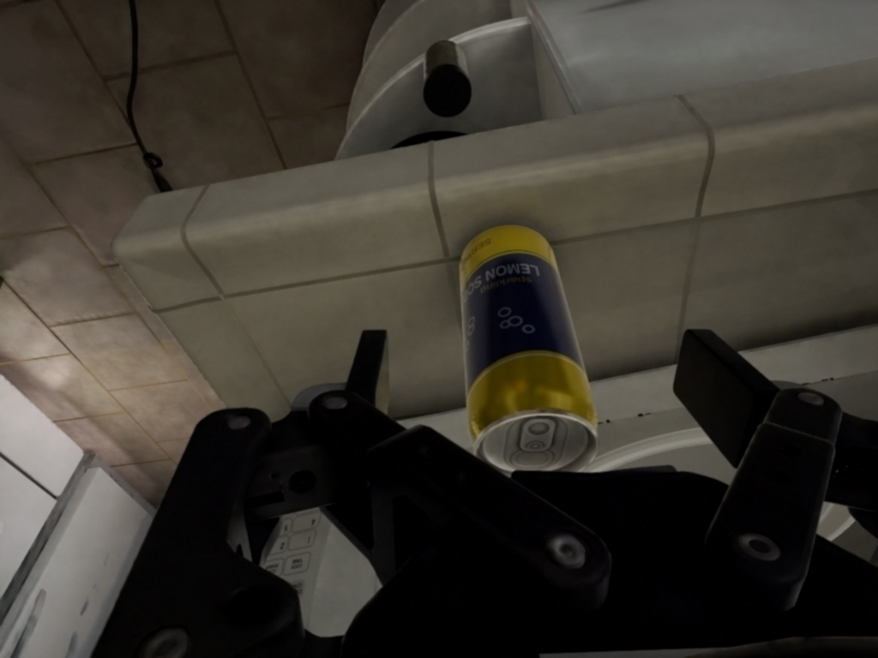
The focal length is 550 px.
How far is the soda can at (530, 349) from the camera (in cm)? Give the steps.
Real size ~ 5.6 cm
Endpoints: (464, 354), (578, 346)
Apparent size = sqrt((578 - 464)**2 + (354 - 346)**2) = 114 px
Depth = focal length * real size / apparent size = 550 * 5.6 / 114 = 27.0 cm
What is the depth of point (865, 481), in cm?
11.2
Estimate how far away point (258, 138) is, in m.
1.258
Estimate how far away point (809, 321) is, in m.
0.390
